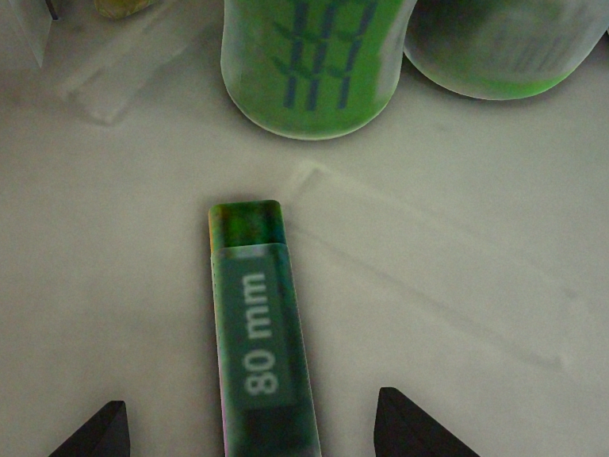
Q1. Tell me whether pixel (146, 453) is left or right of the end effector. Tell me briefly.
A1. Pixel (146, 453)? left.

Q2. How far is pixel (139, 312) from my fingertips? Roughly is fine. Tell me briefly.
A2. I'd put it at 5 centimeters.

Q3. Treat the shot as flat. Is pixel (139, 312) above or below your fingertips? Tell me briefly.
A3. Pixel (139, 312) appears above the fingertips in the shot.

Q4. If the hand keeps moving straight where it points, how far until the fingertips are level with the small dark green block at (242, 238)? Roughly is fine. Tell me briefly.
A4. 5 centimeters forward.

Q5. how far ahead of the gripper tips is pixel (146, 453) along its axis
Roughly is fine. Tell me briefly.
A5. Around 1 centimeter forward.

